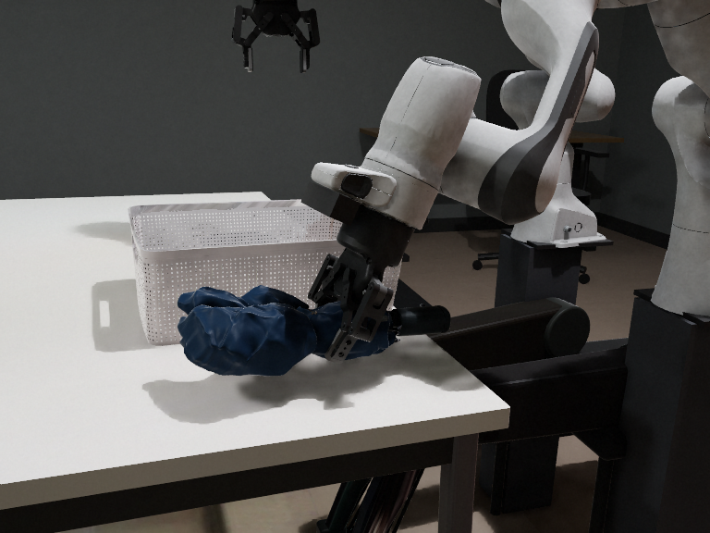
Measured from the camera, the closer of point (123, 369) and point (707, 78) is point (123, 369).
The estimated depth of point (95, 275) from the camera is 112 cm.
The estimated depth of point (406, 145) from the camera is 70 cm.
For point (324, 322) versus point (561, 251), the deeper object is point (561, 251).
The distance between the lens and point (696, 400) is 115 cm.
